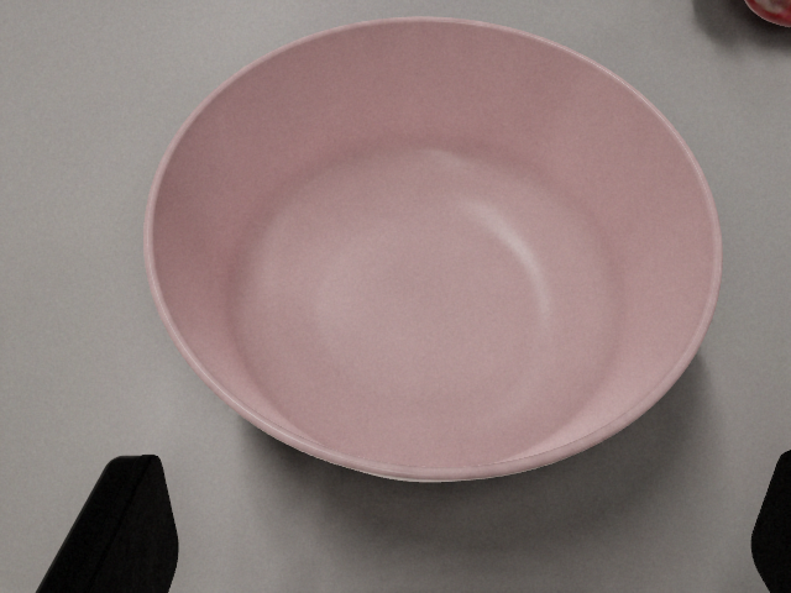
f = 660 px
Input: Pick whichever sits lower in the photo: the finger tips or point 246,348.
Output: the finger tips
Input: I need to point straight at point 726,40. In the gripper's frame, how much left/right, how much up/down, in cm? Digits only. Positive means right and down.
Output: +10.9, -4.0
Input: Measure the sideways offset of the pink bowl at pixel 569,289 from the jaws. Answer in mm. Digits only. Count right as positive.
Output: +36
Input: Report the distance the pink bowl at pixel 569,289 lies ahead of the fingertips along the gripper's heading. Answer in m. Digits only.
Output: 0.070
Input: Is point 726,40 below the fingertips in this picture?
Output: no
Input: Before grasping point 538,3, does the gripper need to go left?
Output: no
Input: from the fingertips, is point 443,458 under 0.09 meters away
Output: yes
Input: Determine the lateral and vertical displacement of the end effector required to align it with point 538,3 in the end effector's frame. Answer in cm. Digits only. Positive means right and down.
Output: +4.4, -5.2
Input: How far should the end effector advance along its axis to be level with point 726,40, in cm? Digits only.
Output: 17.0
